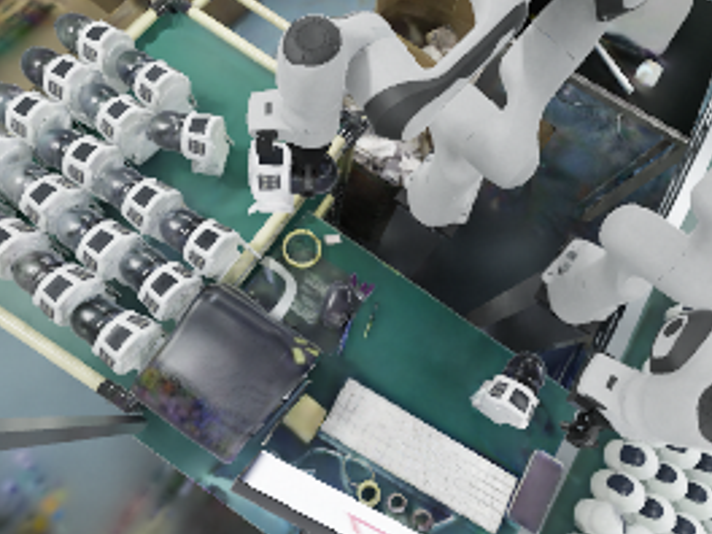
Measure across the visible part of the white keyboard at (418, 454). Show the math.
Real span ≈ 42.2 cm
Edge pixels: (334, 404), (506, 507)
Apparent span = √((506 − 334)² + (507 − 404)²) = 200 px
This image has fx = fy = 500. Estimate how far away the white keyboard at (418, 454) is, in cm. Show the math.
Distance = focal length × real span ÷ apparent span = 500 × 42.2 ÷ 200 = 105.5 cm
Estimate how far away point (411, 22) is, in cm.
216.2
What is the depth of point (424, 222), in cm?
122.7
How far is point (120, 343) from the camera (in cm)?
86.5
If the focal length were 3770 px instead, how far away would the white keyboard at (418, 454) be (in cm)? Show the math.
Distance = focal length × real span ÷ apparent span = 3770 × 42.2 ÷ 200 = 795.5 cm
